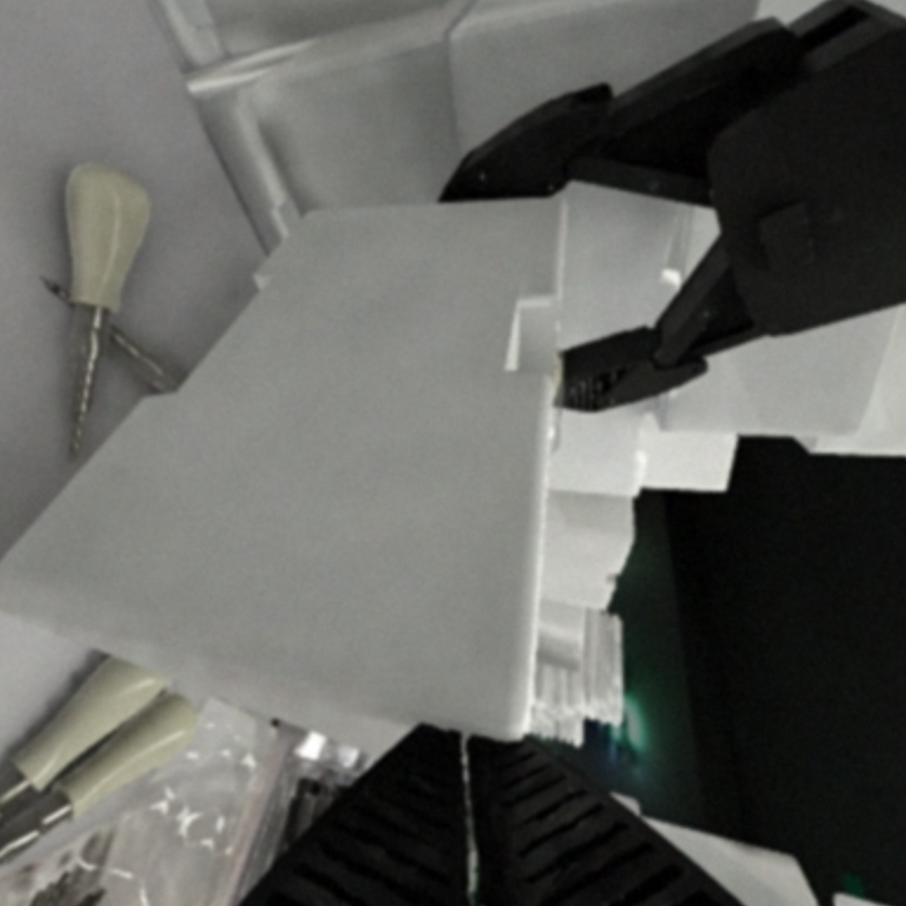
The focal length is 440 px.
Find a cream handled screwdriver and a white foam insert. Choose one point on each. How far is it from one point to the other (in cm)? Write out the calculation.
Cream handled screwdriver: pixel (97, 699), depth ≈ 15.3 cm
White foam insert: pixel (357, 475), depth ≈ 8.8 cm
Offset in the image plane ≈ 13.3 cm
Depth offset = 15.3 - 8.8 = 6.5 cm
Straight-line distance = √(offset in the image plane² + depth offset²) = √(13.3² + 6.5²) = 14.8 cm
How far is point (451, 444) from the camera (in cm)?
9.0
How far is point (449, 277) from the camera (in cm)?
13.2
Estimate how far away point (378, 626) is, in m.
0.068
